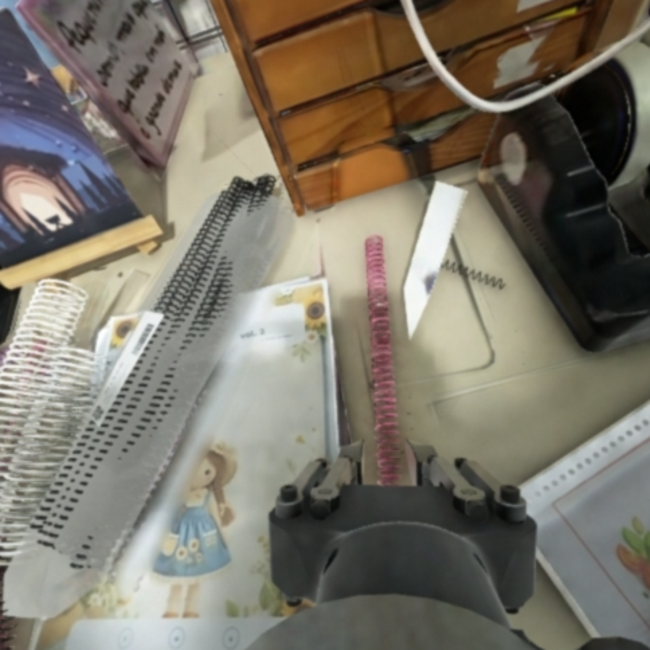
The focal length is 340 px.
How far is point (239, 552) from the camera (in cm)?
22.0
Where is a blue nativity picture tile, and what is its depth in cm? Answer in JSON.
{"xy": [22, 136], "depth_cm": 28.4}
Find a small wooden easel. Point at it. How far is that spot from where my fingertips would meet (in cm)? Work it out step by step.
Where the fingertips would meet: pixel (385, 446), depth ≈ 23.5 cm
Small wooden easel: pixel (113, 241), depth ≈ 34.1 cm
Forward = object depth − fingertip depth = 34.1 − 23.5 = 10.6 cm
Right of the fingertips ≈ -25.8 cm
Down from the fingertips ≈ -17.9 cm
Total distance = √(forward² + right² + down²) = √(10.6² + (-25.8)² + (-17.9)²) = 33.1 cm
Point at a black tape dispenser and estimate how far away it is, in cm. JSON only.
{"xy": [630, 247], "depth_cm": 23.7}
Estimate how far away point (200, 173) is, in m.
0.412
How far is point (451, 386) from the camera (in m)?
0.253
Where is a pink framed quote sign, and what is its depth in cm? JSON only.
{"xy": [108, 34], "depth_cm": 36.9}
